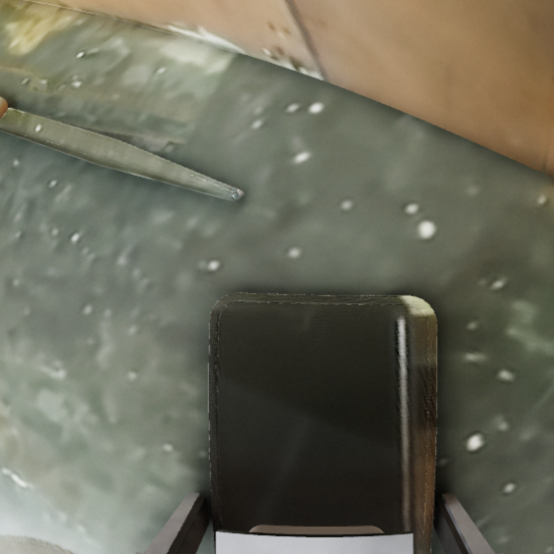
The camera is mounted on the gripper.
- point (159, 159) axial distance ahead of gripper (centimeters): 2.5
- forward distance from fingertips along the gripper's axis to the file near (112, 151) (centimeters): 2.6
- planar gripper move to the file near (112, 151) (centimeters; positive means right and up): -8.8, 13.7
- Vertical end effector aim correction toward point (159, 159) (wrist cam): up
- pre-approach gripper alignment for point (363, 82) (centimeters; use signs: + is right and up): 1.7, 16.5
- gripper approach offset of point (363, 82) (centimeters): 2.9
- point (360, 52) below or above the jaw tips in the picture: above
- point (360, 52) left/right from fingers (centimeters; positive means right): 1.5
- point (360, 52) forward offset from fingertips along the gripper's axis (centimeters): 1.0
